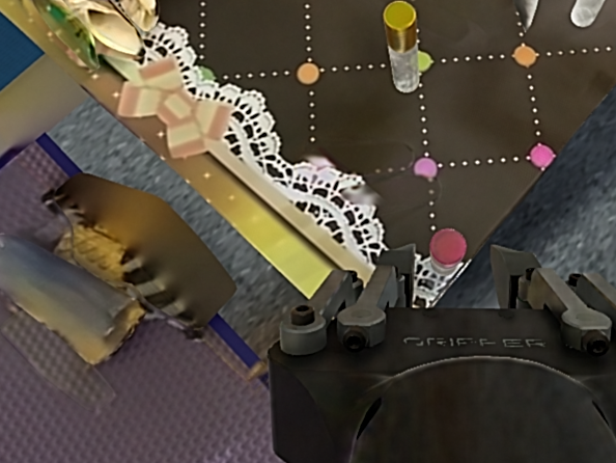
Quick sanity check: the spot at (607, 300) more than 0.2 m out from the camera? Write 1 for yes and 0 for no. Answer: 0
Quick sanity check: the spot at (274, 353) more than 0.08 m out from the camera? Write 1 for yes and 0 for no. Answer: 1
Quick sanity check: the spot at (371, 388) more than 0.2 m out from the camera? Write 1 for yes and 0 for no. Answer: 0
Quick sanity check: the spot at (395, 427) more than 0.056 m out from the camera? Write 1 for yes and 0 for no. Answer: 1
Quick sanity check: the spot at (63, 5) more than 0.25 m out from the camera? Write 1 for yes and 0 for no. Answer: 1
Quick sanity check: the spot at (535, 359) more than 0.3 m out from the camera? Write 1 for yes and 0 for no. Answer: 0
